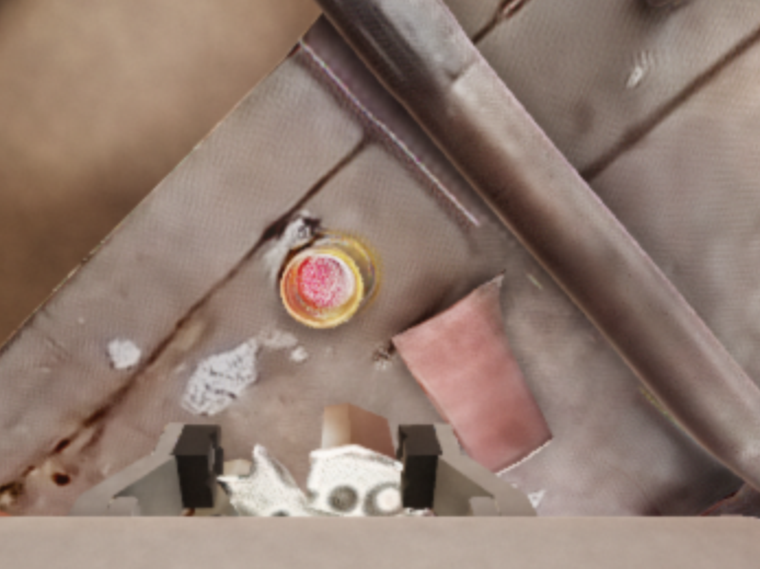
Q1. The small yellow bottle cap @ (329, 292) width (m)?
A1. roughly 0.032 meters

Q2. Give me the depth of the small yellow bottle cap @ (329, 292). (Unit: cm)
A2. roughly 22.4 centimeters

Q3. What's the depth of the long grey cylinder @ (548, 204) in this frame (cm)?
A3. roughly 19.0 centimeters

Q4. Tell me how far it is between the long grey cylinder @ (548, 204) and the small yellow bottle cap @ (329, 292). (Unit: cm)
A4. roughly 8.9 centimeters

